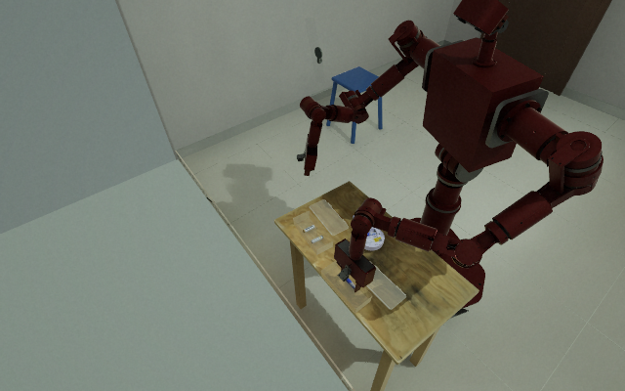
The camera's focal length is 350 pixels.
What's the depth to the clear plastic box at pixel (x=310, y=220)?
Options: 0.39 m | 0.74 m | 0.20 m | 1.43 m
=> 1.43 m
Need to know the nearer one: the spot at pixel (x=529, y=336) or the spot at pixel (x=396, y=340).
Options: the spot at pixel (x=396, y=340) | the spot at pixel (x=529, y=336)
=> the spot at pixel (x=396, y=340)
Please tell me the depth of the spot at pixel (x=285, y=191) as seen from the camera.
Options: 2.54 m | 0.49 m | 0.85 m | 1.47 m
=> 2.54 m
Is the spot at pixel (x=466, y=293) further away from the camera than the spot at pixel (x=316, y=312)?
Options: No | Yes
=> No
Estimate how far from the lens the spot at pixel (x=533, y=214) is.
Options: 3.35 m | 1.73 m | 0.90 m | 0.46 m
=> 0.90 m
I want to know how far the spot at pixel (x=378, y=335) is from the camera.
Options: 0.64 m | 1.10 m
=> 1.10 m
